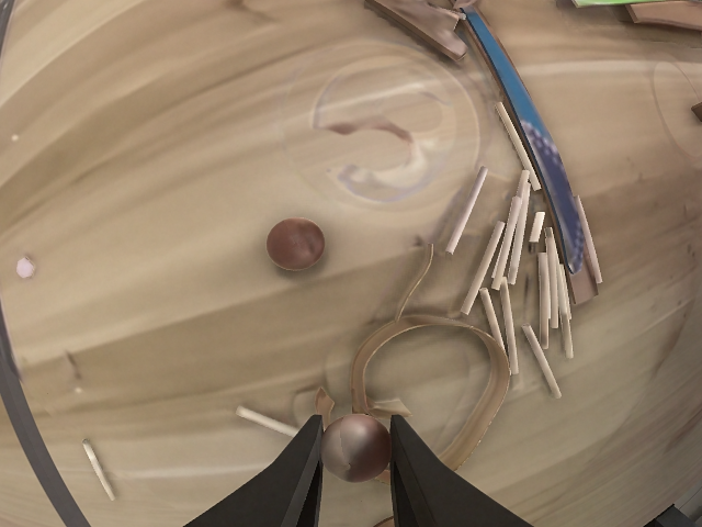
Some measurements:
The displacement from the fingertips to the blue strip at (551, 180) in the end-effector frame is 0.100 meters to the right, 0.075 meters up and 0.079 meters forward.
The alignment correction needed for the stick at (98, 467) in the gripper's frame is 0.178 meters to the left and 0.104 meters down.
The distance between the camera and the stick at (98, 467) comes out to 0.165 meters.
